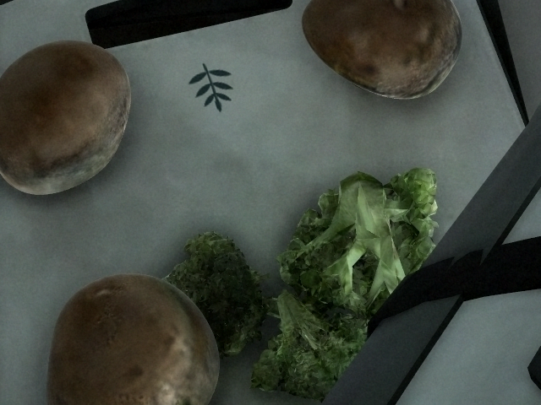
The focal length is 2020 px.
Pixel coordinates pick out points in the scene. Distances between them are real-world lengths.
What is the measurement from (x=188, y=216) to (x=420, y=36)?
0.342ft

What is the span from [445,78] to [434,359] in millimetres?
504

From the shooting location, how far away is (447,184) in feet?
2.401

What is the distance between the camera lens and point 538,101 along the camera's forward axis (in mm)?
814

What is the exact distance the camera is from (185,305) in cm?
65.9

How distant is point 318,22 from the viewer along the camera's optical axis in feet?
2.318

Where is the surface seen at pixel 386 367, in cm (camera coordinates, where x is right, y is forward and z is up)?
(1.5, 25.7, -2.1)

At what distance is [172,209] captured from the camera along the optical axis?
28.42 inches

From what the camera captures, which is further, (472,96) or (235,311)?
(472,96)

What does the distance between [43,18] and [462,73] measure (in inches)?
6.24

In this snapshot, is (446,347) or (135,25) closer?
(446,347)

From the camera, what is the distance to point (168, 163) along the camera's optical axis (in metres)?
0.730

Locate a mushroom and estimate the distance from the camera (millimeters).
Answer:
[43,89], 688 millimeters

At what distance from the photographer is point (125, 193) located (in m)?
0.724

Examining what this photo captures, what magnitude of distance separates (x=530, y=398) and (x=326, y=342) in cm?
43.4

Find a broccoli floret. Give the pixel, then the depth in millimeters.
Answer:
(334, 251), 699 millimeters

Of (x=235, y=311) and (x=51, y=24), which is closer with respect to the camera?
(x=235, y=311)

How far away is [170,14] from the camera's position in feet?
2.529

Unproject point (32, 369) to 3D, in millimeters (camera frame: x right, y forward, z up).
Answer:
(-82, 691, -57)
